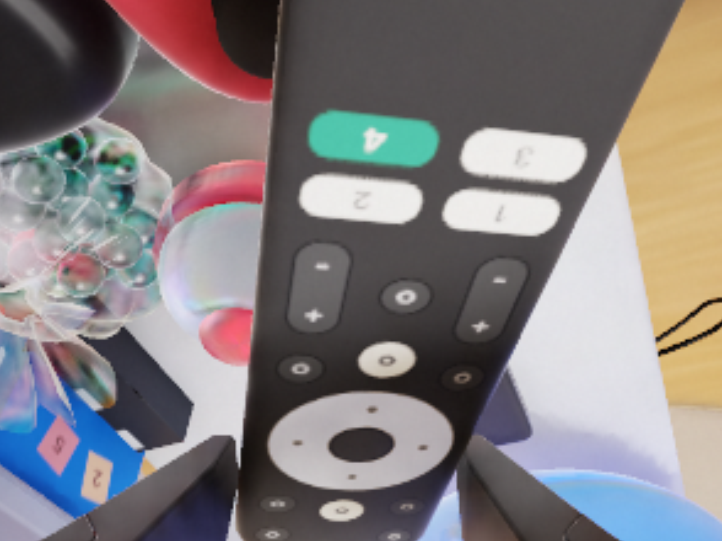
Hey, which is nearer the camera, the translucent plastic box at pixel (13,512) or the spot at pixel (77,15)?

spot at pixel (77,15)

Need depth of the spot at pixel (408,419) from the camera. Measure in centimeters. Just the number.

11

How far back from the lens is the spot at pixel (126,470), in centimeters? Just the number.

28

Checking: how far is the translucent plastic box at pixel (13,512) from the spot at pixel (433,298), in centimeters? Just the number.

18

